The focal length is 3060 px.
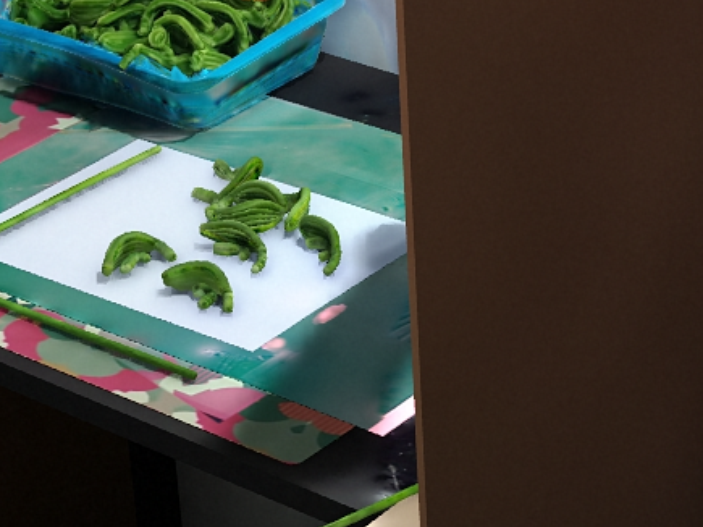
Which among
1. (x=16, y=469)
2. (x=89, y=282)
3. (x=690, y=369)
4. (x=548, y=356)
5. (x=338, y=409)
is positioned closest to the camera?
(x=548, y=356)

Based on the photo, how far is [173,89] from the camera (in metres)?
2.384

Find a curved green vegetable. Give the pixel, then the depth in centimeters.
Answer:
(220, 228), 224.0 centimeters

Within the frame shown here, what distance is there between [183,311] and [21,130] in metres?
0.352

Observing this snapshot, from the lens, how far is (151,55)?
241.0 centimetres

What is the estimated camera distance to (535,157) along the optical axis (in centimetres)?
159.7

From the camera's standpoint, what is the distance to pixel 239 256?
2.228 metres

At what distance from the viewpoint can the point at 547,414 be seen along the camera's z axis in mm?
1676

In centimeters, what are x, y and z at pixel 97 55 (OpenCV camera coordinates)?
(-20.2, -16.5, 243.2)

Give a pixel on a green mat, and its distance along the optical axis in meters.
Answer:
(356, 361), 2.093 meters

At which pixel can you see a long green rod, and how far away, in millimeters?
(54, 322), 2155 millimeters

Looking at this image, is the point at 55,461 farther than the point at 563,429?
Yes

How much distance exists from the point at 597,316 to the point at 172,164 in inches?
29.64

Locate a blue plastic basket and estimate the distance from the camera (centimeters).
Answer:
(246, 86), 245.0 centimeters

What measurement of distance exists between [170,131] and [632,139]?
2.702 feet

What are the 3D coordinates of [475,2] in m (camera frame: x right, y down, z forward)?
(0.062, -0.129, 1.515)

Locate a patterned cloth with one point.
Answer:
(272, 438)

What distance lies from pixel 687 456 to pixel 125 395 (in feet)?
1.424

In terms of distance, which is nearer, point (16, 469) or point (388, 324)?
point (388, 324)

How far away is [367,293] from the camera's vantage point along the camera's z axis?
85.76 inches

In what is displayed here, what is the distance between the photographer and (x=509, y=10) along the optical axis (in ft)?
5.055

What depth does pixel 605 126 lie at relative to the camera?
164.4cm
